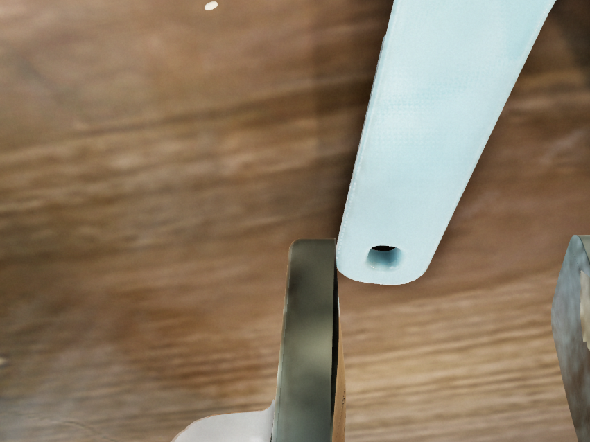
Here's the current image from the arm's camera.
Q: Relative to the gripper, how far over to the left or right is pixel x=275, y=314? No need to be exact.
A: left: 3 cm
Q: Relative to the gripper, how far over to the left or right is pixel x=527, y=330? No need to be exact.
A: right: 3 cm
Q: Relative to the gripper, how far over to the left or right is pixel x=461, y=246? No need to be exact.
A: right: 1 cm
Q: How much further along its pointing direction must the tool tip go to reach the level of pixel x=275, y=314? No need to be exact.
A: 4 cm
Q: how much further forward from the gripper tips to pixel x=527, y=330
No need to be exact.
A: 4 cm
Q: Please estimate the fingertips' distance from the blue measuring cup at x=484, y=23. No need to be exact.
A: 4 cm
